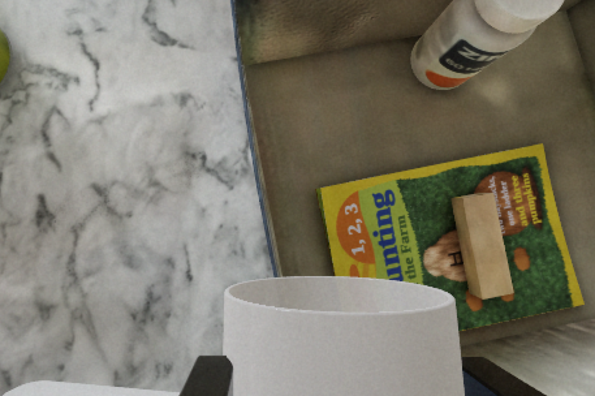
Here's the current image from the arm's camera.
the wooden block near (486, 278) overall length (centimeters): 7.7
